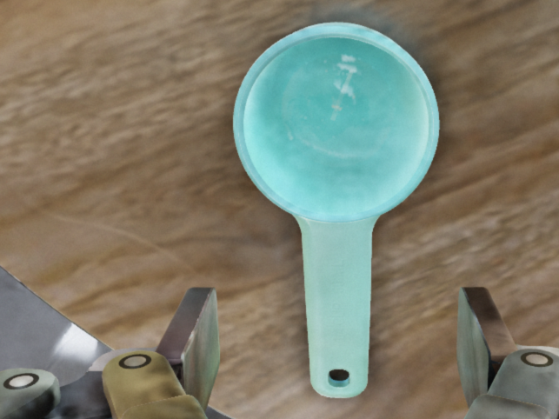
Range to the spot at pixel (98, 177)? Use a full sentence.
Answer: The camera depth at the spot at pixel (98, 177) is 271mm.
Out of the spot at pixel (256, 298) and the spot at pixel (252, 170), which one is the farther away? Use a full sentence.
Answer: Of the spot at pixel (256, 298) and the spot at pixel (252, 170), the one farther from the camera is the spot at pixel (256, 298).
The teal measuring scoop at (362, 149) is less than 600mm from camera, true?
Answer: yes
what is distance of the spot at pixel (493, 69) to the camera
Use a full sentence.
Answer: Along the camera's viewing axis, the spot at pixel (493, 69) is 244mm out.
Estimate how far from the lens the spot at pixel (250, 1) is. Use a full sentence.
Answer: Seen from the camera, the spot at pixel (250, 1) lies at a depth of 247mm.
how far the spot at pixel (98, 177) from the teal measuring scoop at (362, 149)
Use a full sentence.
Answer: The spot at pixel (98, 177) and the teal measuring scoop at (362, 149) are 95mm apart.
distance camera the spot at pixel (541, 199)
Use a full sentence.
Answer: The spot at pixel (541, 199) has a depth from the camera of 255mm.
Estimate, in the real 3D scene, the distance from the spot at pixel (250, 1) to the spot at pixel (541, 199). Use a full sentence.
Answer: The estimated distance from the spot at pixel (541, 199) to the spot at pixel (250, 1) is 122mm.
